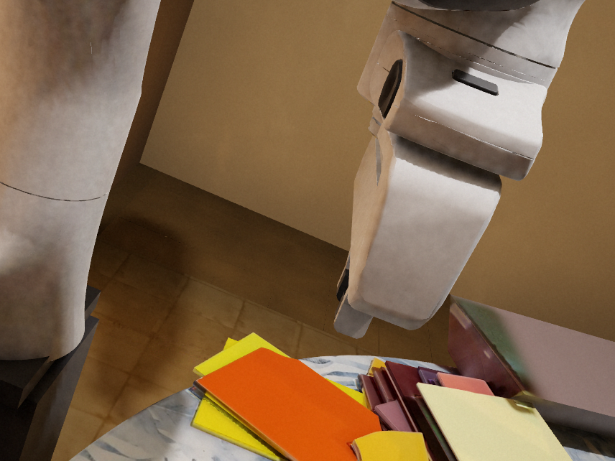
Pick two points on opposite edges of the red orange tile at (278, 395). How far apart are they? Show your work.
Physical span ≈ 14.2 cm
Opposite edges: (234, 361), (357, 456)
Apparent span = √((357 - 234)² + (456 - 361)²) = 155 px
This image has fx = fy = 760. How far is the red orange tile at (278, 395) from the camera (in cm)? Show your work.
Depth = focal length · physical span / apparent span = 760 · 14.2 / 155 = 69.6 cm
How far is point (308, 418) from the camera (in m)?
0.677
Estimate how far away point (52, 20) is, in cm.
45.6
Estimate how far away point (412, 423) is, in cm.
72.0
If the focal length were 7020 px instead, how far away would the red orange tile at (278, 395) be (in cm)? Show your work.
Depth = focal length · physical span / apparent span = 7020 · 14.2 / 155 = 643.1 cm
